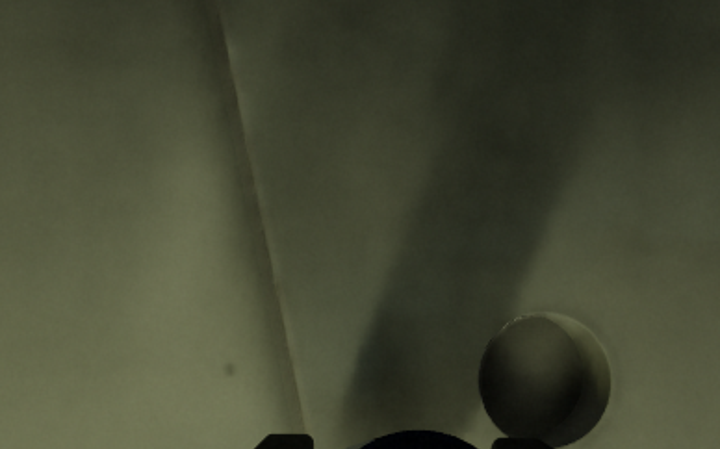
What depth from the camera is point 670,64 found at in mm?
159

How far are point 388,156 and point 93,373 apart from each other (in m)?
0.050

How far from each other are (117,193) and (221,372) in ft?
0.094

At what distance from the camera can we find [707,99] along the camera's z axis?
0.523 ft

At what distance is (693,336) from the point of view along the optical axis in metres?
0.157

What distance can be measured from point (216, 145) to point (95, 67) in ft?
0.067

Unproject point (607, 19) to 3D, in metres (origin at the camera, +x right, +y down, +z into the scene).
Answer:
(0.033, -0.027, 0.159)

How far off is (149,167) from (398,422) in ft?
0.162

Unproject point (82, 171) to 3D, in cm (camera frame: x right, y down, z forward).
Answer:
(-3.9, -0.7, 16.7)

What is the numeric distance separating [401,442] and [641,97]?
0.081m

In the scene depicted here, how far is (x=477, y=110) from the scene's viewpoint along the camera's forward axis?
157 mm

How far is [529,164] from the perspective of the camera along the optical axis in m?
0.157

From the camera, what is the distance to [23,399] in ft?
0.538

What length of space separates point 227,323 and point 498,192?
0.042 meters

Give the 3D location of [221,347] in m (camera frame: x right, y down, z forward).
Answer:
(-0.019, 0.017, 0.166)

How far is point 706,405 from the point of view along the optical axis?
15.7 centimetres

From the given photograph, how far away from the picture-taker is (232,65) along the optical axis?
155 millimetres

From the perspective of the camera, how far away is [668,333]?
0.515 ft
